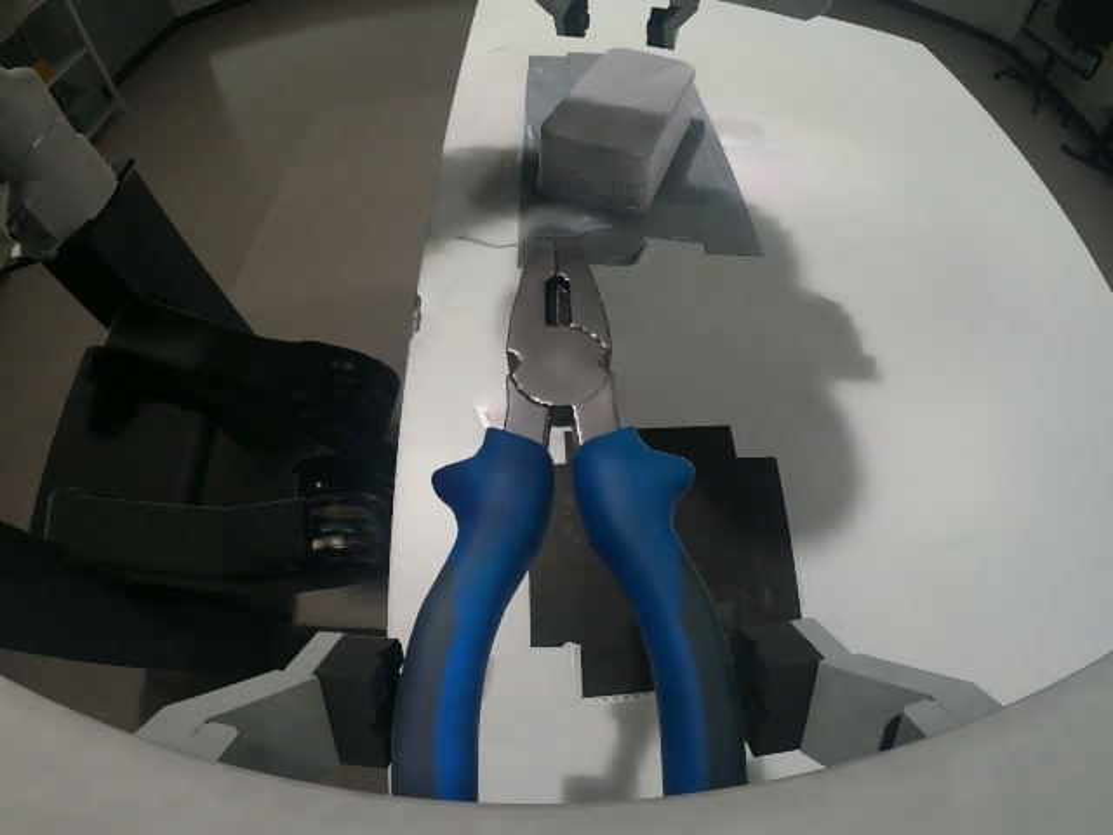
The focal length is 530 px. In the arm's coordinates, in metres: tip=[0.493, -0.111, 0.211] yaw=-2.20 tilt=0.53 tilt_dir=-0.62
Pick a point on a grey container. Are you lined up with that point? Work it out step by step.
Grey container: pixel (625, 87)
Going straight down, the gripper lands at: (565, 660)
Error right in the picture: about 0.058 m
Error up in the picture: about 0.380 m
Picture right, in the arm's axes = (cos(yaw), sin(yaw)) = (cos(-2.20), sin(-2.20)) = (-0.589, -0.808)
Picture up, in the arm's axes = (-sin(yaw), cos(yaw)) = (0.808, -0.589)
Move = error right * picture right + error up * picture up = 0.058 * (-0.589, -0.808) + 0.380 * (0.808, -0.589) = (0.273, -0.271) m
New position = tip + move = (0.493, -0.111) + (0.273, -0.271) = (0.766, -0.382) m
Length of the move = sqrt(0.273^2 + (-0.271)^2) = 0.385 m
Lined up (within 0.02 m)? 0.385 >= 0.02, so no
